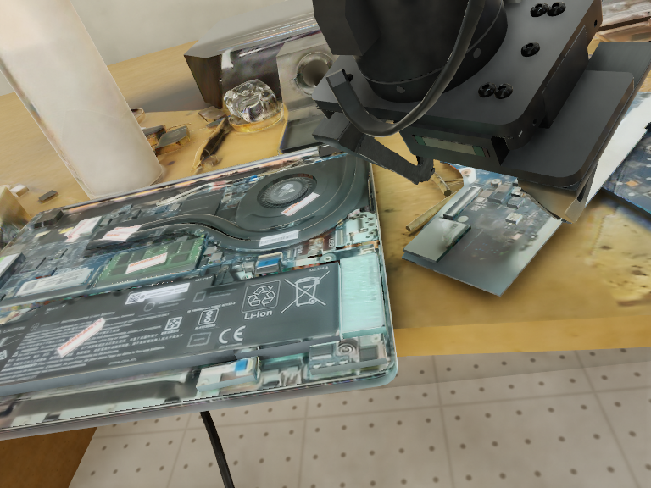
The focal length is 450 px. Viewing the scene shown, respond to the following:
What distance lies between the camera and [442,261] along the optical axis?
245 mm

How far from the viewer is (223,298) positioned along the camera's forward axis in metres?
0.249

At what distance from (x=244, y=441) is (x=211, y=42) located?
2.810ft

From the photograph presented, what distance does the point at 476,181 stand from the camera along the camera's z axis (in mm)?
291

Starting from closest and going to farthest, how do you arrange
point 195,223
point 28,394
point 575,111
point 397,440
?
point 575,111 → point 28,394 → point 195,223 → point 397,440

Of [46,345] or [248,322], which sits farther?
[46,345]

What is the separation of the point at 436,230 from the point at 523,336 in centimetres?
7.8

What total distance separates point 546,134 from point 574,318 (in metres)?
0.090

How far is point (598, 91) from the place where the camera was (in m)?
0.156

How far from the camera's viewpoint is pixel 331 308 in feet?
0.726

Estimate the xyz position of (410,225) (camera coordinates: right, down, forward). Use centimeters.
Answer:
(5.2, -1.1, 27.7)

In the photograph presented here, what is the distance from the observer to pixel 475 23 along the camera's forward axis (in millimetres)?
116

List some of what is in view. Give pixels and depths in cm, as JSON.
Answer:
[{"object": "black cord", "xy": [214, 444], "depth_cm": 23.3}]

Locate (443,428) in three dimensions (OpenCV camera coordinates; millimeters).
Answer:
(249, 388, 950)

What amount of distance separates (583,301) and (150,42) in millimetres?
1096

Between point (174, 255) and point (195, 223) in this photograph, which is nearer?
point (174, 255)

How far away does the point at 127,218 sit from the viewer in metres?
0.363

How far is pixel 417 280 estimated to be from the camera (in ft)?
0.803
